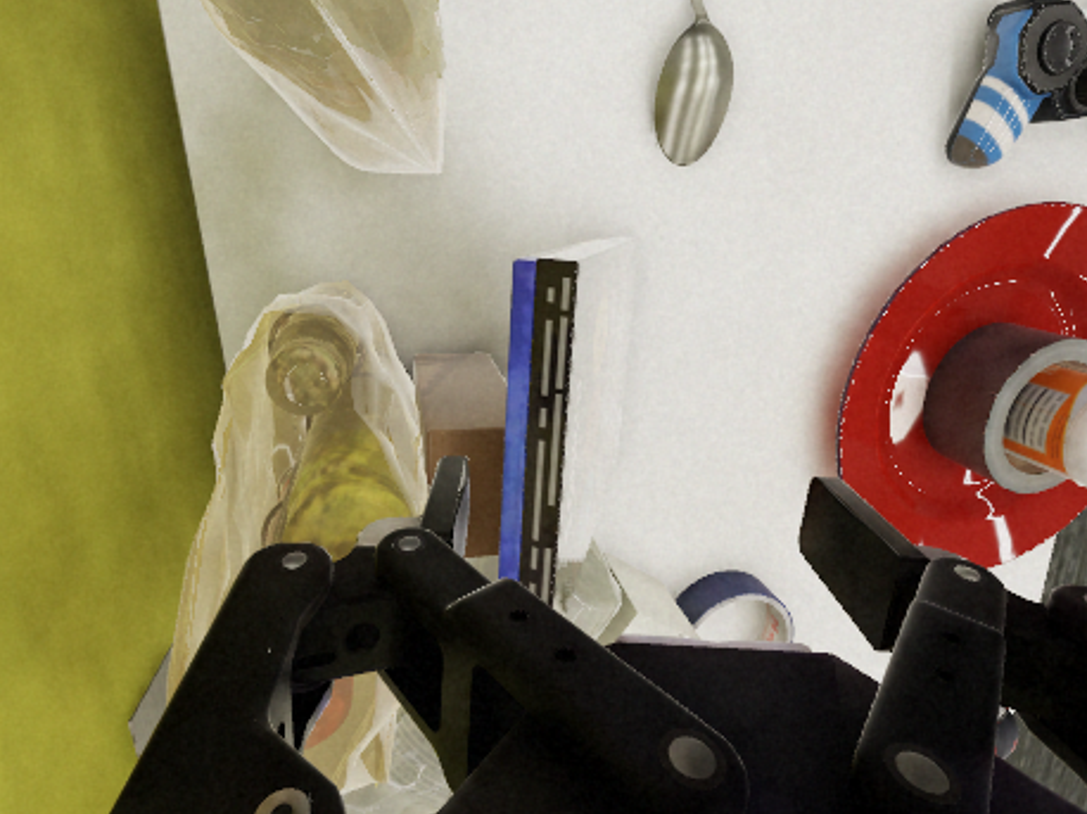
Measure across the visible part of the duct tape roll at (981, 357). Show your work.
True span ≈ 9.8 cm
Opposite edges: (976, 474), (1047, 332)
Apparent span = √((1047 - 976)² + (474 - 332)²) = 159 px
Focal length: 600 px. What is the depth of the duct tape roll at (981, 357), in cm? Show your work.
Distance from the camera = focal length · true span / apparent span = 600 · 9.8 / 159 = 37.0 cm
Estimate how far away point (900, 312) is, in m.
0.365
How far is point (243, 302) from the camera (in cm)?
29.8
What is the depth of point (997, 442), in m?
0.369
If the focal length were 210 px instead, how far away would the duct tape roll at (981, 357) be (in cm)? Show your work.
Distance from the camera = focal length · true span / apparent span = 210 · 9.8 / 159 = 12.9 cm
